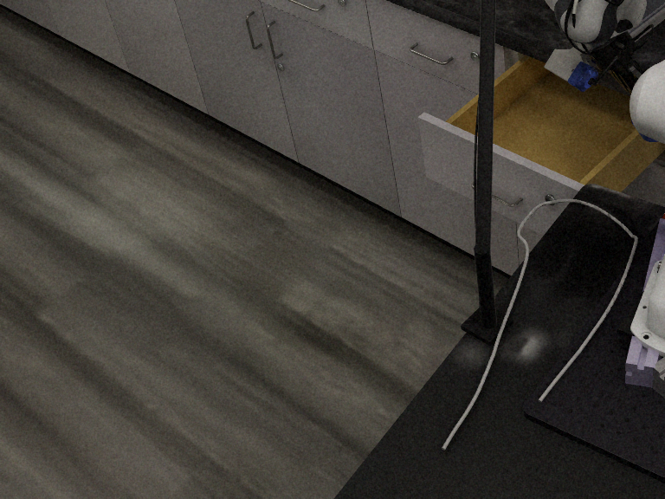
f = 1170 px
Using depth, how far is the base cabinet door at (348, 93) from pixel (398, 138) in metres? 0.18m
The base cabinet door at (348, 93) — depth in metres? 2.95m
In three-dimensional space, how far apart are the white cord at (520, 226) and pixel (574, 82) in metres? 0.26m
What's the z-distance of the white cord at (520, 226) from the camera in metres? 1.98m
